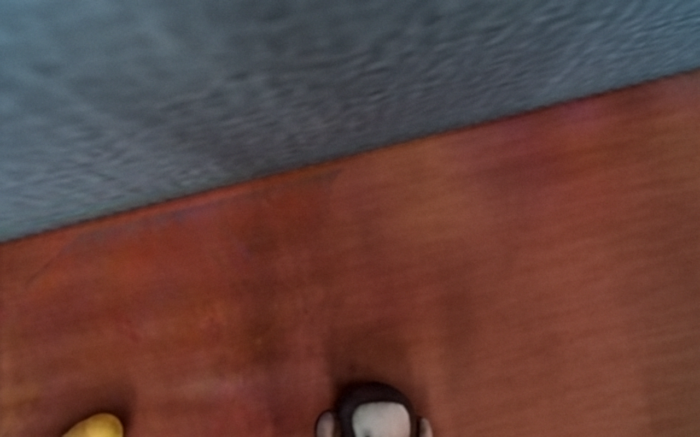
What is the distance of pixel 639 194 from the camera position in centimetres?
18.7

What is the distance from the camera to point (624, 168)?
7.43 inches

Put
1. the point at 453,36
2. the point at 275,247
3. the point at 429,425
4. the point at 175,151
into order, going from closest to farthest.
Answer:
1. the point at 453,36
2. the point at 175,151
3. the point at 429,425
4. the point at 275,247

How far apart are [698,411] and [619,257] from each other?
6.7 cm

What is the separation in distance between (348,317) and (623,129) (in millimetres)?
143

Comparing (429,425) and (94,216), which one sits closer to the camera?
(429,425)

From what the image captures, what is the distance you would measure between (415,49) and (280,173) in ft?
0.30

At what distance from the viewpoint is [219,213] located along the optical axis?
0.596 feet

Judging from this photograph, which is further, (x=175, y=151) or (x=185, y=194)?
(x=185, y=194)

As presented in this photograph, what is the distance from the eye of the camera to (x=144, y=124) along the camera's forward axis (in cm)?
11.3

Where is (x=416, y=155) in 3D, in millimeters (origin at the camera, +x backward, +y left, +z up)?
(-187, -28, 27)

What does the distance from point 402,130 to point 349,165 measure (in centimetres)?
2.6

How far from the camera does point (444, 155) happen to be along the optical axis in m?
0.19

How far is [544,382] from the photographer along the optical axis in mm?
176

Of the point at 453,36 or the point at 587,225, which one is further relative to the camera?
the point at 587,225

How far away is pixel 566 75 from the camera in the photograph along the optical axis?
0.16 meters

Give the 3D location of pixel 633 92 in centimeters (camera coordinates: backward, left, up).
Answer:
(-19.4, -12.4, 5.6)

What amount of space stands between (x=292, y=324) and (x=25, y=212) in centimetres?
10.4

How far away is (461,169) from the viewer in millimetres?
187

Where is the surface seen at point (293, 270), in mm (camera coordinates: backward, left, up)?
(-179, 23, -21)

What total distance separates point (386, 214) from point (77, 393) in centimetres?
14.0

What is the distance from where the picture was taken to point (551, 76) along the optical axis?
160 mm

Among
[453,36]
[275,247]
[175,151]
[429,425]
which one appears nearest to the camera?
[453,36]
